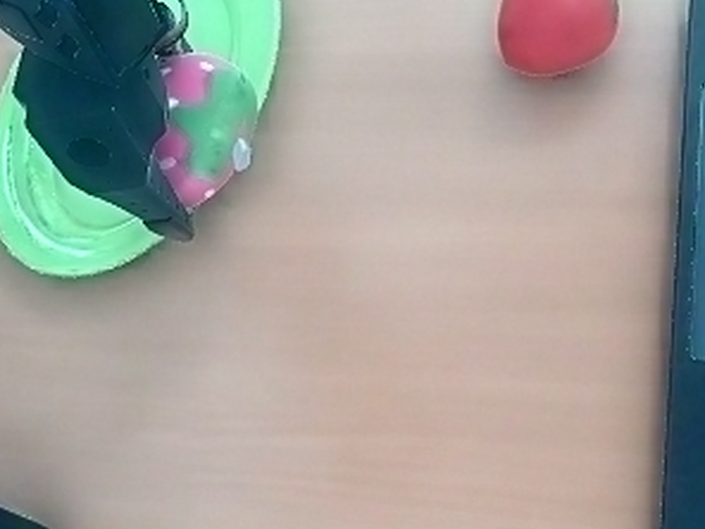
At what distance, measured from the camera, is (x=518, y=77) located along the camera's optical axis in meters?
0.470

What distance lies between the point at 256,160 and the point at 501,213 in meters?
0.130

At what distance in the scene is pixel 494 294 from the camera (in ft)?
1.385

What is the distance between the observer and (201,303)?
1.537ft

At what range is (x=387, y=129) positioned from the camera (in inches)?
18.91

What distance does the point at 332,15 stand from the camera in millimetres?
526

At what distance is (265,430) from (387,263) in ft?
0.297

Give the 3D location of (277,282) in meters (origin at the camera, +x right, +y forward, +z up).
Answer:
(-0.034, 0.460, -0.008)

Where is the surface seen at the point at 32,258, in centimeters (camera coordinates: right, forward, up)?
(-15.6, 49.3, 0.3)

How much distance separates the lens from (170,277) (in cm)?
48.1

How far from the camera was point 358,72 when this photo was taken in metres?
0.502

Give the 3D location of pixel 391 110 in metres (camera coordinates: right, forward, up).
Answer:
(0.019, 0.485, 0.073)

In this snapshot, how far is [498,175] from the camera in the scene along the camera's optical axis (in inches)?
17.66

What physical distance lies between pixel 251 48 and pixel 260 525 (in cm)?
24.1

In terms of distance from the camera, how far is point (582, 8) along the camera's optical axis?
1.381ft
